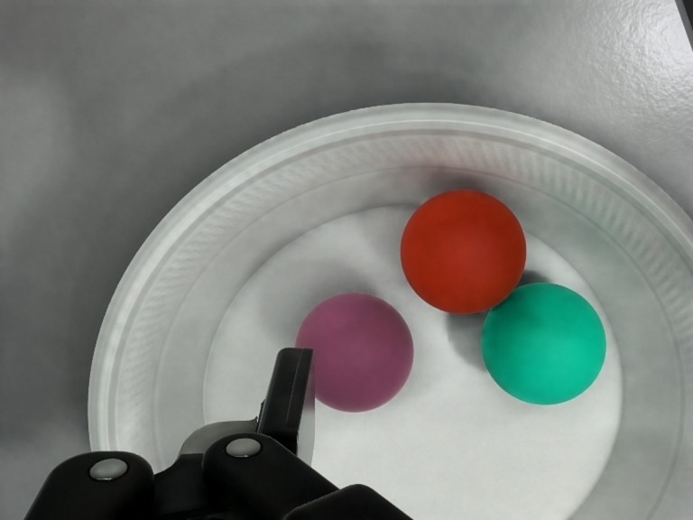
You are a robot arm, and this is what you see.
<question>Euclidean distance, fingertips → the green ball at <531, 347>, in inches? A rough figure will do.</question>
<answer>3 in</answer>
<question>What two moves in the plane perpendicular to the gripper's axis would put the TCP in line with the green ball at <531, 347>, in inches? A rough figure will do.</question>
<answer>1 in to the right, 1 in down</answer>
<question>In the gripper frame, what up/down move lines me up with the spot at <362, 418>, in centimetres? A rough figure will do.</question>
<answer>7 cm down</answer>
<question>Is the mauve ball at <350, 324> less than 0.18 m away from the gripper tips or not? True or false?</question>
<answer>true</answer>
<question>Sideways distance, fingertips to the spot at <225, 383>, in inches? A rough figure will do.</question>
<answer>3 in to the left</answer>
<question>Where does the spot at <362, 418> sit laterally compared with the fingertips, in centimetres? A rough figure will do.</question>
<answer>3 cm to the left</answer>
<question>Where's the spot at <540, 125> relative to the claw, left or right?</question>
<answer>right</answer>
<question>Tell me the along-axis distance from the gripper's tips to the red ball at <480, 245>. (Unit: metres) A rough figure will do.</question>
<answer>0.06 m</answer>
